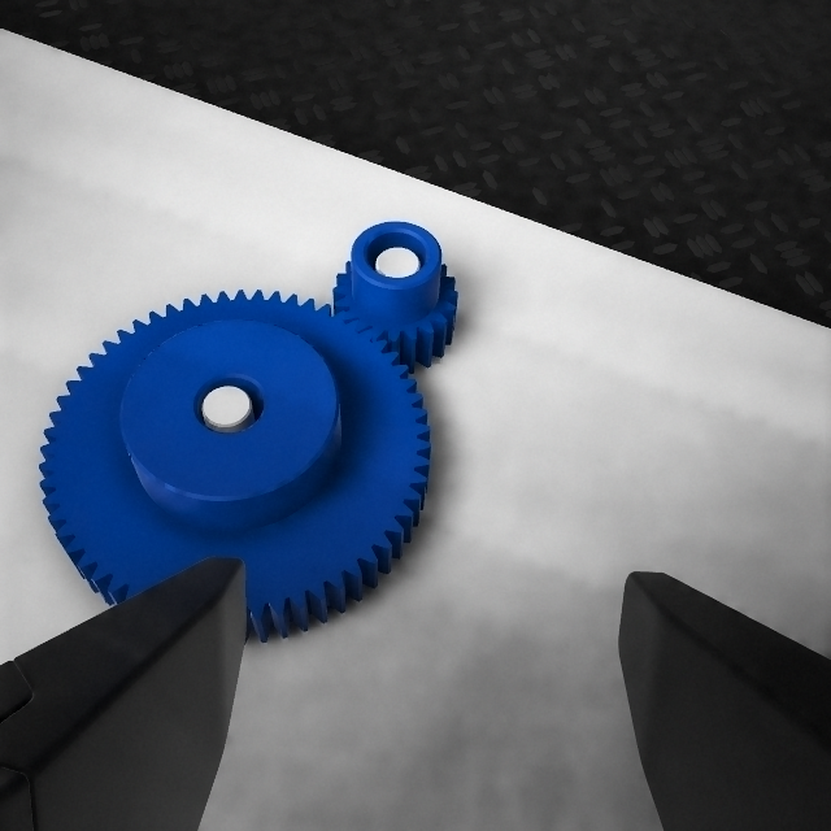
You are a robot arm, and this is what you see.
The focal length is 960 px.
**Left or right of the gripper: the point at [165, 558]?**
Left

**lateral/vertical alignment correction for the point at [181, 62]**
Left by 58 millimeters and up by 67 millimeters

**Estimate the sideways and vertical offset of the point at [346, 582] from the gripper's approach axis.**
Left by 13 millimeters and down by 14 millimeters

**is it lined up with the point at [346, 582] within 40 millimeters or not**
Yes

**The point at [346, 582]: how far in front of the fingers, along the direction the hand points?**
34 millimeters

